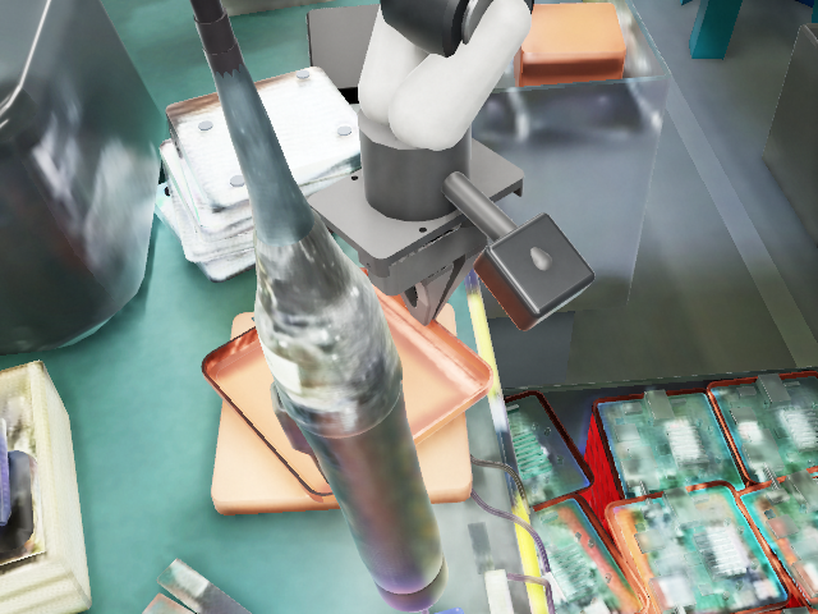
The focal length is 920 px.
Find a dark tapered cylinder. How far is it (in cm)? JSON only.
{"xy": [375, 490], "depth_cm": 31.3}
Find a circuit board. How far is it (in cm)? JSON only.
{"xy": [676, 572], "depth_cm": 79.8}
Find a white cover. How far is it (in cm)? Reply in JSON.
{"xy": [240, 264], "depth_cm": 63.8}
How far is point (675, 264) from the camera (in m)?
1.715
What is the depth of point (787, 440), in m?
0.910
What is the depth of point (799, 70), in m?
1.736
